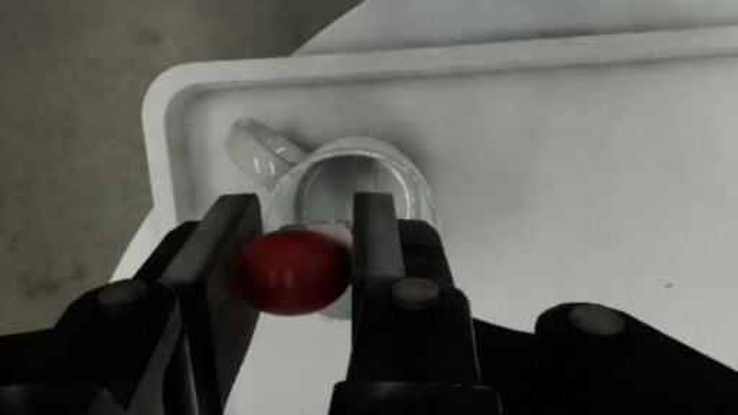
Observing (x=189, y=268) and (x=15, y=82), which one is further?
(x=15, y=82)

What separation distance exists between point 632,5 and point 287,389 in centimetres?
30.6

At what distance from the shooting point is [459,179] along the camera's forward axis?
0.371 m

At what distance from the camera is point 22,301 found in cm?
116.5

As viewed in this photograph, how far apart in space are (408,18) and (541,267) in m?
0.167

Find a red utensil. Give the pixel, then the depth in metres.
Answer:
(313,278), 0.084 metres

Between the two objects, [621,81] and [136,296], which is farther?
[621,81]

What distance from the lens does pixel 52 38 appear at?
3.537 ft

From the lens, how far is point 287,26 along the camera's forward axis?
42.15 inches

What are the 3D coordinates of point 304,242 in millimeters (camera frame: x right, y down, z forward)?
(-9, 5, 86)

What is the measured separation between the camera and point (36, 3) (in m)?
1.068

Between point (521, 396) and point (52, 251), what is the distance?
1.237 m

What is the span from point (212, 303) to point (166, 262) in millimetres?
15

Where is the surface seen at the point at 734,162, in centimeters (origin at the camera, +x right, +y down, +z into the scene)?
(21.4, -2.7, 36.8)

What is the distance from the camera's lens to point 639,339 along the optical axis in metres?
0.063

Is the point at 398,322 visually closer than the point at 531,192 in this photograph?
Yes

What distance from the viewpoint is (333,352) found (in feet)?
1.276

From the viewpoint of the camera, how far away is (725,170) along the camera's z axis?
0.369m
